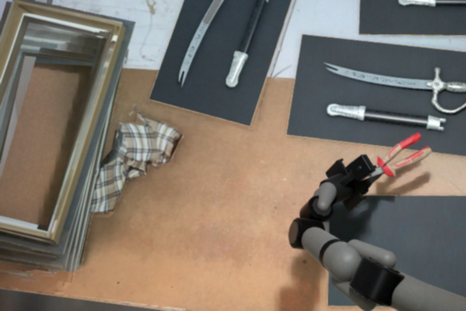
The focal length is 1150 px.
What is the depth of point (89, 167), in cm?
252.1
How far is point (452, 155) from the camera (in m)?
2.645
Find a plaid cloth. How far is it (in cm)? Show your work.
Position in the image: (139, 146)
Edges: (109, 212), (156, 118)
Size in pixels = sqrt((156 - 109)^2 + (212 - 118)^2) = 105 px
Actual size: about 24.5 cm
Distance from the camera = focal length * actual size / size in pixels = 1150 * 24.5 / 105 = 268.3 cm
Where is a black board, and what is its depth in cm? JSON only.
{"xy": [324, 93], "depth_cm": 271.7}
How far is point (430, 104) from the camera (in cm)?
268.5
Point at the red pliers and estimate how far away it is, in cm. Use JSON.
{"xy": [391, 152], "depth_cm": 253.2}
